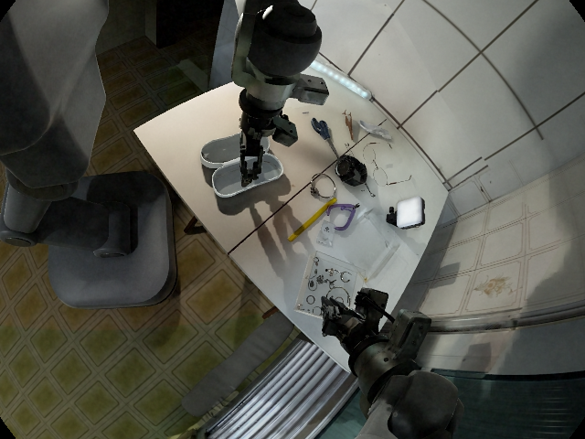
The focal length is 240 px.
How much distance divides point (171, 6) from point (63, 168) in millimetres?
1884

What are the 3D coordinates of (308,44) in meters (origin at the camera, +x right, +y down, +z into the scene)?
(0.018, -0.194, 0.221)

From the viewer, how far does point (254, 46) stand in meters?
0.223

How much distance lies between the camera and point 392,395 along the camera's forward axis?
7.08 inches

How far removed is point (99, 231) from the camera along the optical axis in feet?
2.142

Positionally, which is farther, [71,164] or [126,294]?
[126,294]

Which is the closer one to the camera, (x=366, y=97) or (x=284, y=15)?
(x=284, y=15)

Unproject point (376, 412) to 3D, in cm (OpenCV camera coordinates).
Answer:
(7.8, 18.1, 16.8)

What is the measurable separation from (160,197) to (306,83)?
2.688 feet

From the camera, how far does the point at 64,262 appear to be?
25.49 inches

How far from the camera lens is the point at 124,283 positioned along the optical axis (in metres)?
0.732

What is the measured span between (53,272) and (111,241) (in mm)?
349

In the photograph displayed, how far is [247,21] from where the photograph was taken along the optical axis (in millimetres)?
205

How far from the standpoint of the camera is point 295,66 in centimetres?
24.6

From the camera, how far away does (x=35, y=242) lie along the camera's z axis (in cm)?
43.4

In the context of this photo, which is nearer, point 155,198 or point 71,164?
point 71,164

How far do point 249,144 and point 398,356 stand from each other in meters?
0.372
